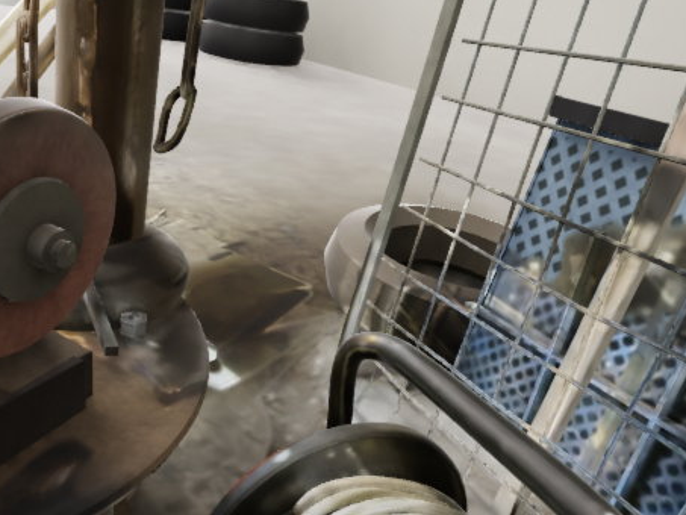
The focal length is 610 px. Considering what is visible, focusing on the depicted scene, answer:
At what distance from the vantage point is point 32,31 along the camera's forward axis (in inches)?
15.01

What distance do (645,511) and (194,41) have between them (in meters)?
0.593

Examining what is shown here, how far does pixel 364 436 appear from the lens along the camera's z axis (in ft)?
1.274

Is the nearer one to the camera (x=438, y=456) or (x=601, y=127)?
(x=438, y=456)

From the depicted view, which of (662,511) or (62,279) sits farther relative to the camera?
(662,511)

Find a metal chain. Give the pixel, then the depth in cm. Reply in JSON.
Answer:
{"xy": [190, 87], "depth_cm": 42.7}

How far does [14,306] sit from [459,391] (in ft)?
0.727

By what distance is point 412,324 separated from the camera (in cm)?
88.3

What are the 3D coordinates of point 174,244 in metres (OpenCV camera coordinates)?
(-0.152, -0.011, 0.536)

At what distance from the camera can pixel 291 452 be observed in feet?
1.236

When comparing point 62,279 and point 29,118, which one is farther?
point 62,279

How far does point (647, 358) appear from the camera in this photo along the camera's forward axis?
24.65 inches

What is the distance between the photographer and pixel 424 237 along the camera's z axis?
3.874 feet

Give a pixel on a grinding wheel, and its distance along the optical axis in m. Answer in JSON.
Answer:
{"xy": [9, 217], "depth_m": 0.243}

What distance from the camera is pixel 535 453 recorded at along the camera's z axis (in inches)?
10.32

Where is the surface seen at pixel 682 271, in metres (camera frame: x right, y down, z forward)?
(0.243, 0.013, 0.470)

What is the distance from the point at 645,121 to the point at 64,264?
0.573m

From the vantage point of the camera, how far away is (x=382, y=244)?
0.812 m

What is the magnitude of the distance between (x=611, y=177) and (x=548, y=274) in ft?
0.399
